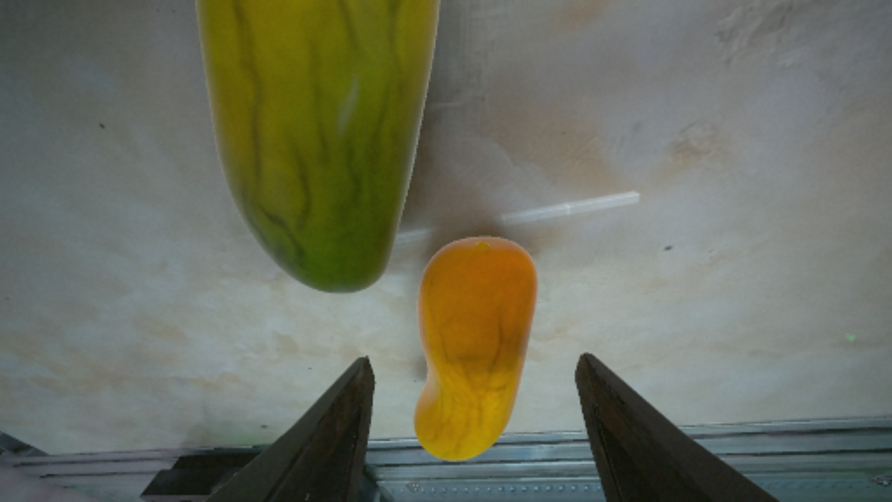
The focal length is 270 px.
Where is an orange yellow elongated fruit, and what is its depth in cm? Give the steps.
Pixel: (467, 373)
Endpoints: (421, 347), (527, 350)
Size in pixels = sqrt((527 - 421)^2 + (350 - 347)^2) = 106 px
Physical size: about 4.0 cm
Distance from the camera = focal length * physical size / size in pixels = 270 * 4.0 / 106 = 10.2 cm
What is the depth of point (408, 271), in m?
0.126
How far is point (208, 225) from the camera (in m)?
0.119
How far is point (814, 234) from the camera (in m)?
0.105
